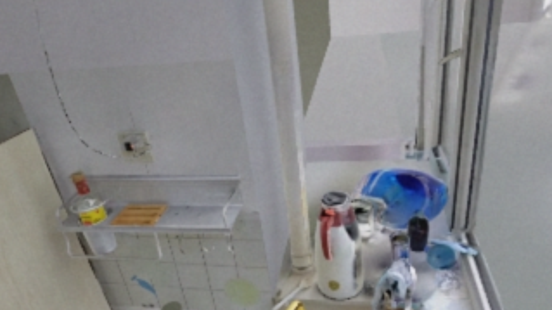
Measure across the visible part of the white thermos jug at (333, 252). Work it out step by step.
Actual size: about 13.9 cm
Edge pixels: (315, 252), (363, 252)
Size in pixels = 363 - 315 = 48 px
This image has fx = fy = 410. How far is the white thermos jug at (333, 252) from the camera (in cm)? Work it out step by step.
Depth = focal length * actual size / size in pixels = 410 * 13.9 / 48 = 118.7 cm
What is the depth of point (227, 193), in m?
1.10
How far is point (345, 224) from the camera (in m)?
1.13
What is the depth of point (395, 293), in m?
1.16
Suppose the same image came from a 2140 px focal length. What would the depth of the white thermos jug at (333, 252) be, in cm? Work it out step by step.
Depth = focal length * actual size / size in pixels = 2140 * 13.9 / 48 = 619.7 cm
